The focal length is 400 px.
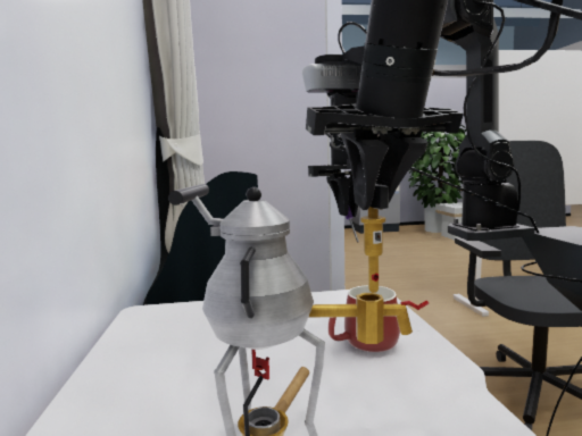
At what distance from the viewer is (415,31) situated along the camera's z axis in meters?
0.29

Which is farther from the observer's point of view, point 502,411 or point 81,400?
point 81,400

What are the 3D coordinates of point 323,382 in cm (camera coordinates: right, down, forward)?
(4.6, 23.5, 56.8)

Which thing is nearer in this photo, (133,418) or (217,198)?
(133,418)

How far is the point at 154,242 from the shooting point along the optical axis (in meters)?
1.31

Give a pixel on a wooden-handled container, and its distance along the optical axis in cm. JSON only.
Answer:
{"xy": [297, 379], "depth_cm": 47.4}

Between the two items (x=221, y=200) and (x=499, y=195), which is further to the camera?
(x=221, y=200)

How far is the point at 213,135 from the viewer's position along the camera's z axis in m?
1.79

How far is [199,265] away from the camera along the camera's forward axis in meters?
1.14

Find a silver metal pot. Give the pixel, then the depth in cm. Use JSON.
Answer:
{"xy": [255, 267], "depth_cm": 36.2}

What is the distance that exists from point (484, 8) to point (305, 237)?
1340 mm

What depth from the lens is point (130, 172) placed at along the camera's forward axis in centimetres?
106.0

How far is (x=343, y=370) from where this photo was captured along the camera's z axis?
59.7cm

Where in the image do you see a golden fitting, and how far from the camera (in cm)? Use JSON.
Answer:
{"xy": [373, 216], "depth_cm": 38.0}

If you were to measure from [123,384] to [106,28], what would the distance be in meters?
0.78

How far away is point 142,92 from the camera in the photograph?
4.125 ft

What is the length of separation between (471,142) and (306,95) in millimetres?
1191

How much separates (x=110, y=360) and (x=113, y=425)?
0.592ft

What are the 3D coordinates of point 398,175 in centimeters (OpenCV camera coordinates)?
(9.7, -3.8, 35.6)

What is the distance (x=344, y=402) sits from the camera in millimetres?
519
